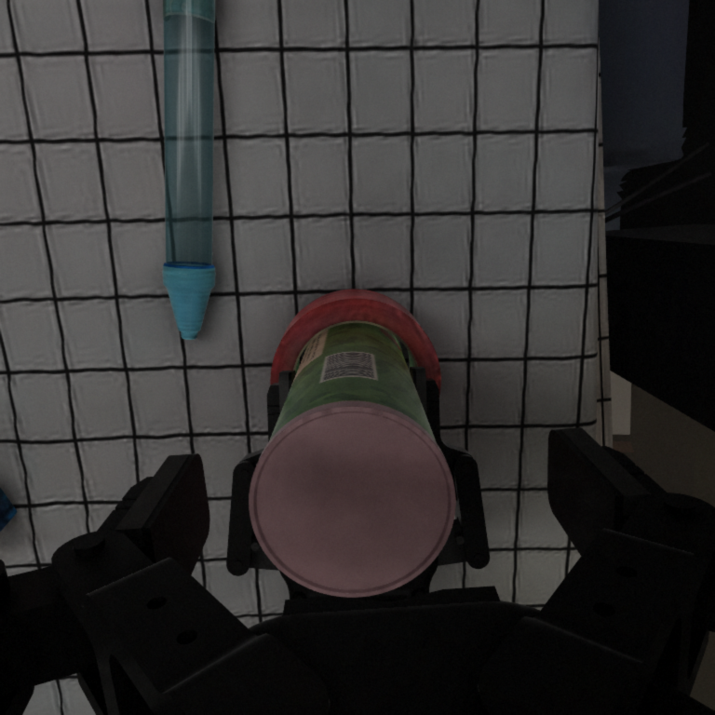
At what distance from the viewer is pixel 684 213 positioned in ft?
3.021

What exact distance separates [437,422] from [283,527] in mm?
137

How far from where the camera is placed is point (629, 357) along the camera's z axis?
57.8 cm

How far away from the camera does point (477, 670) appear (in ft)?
0.230

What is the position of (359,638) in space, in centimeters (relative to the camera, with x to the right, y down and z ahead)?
(0.0, 3.7, 7.7)

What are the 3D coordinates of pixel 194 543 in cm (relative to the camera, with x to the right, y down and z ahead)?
(-3.7, 4.2, 13.4)

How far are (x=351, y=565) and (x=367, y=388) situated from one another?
5.8 centimetres

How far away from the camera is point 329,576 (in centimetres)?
19.2

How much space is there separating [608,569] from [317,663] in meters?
0.040

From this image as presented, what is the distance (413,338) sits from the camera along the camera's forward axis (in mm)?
342

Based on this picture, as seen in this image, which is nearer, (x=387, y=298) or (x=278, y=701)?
(x=278, y=701)

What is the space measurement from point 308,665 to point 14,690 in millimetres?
57

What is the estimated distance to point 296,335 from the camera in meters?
0.339

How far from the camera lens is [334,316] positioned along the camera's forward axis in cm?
33.7

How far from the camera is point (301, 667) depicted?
0.061 meters

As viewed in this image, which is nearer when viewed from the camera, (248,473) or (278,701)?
(278,701)

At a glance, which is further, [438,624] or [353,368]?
[353,368]
